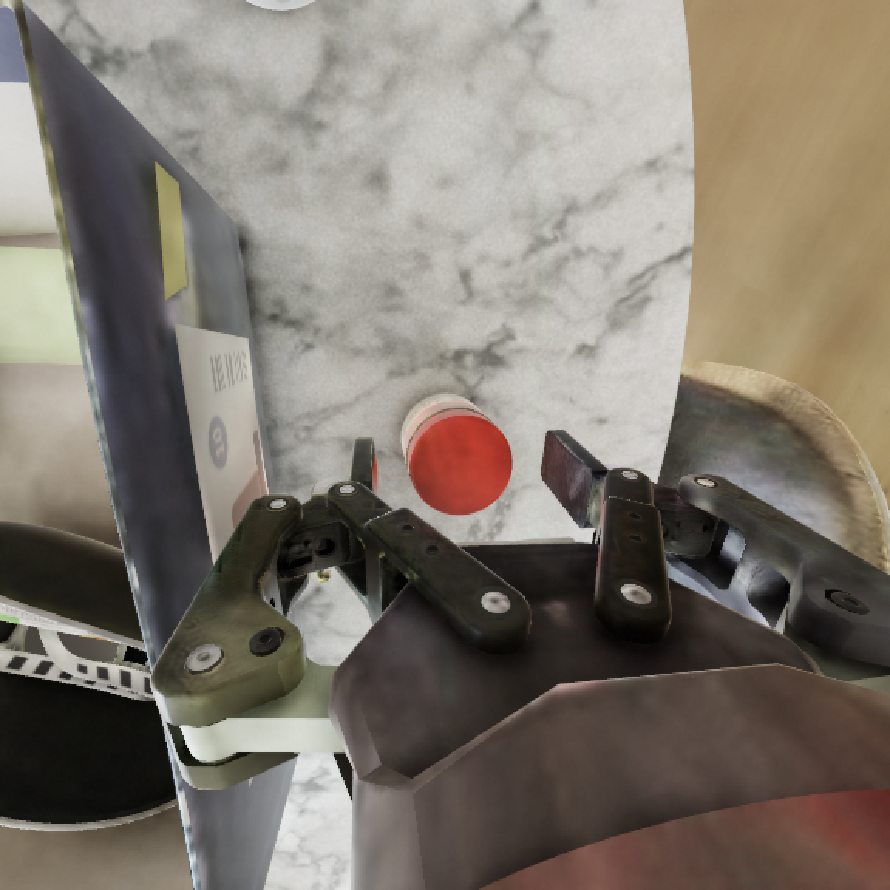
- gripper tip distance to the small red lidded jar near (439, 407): 2.5 centimeters
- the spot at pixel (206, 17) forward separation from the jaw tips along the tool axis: 8.2 centimeters
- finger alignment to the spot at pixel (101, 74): left 14.4 centimeters, up 14.1 centimeters
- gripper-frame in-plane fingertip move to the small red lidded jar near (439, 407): left 0.4 centimeters, up 1.0 centimeters
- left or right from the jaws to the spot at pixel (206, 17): left
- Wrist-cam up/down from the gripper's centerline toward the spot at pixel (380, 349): up
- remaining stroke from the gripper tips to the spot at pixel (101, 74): 7.8 centimeters
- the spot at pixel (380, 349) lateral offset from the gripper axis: left 2.9 centimeters
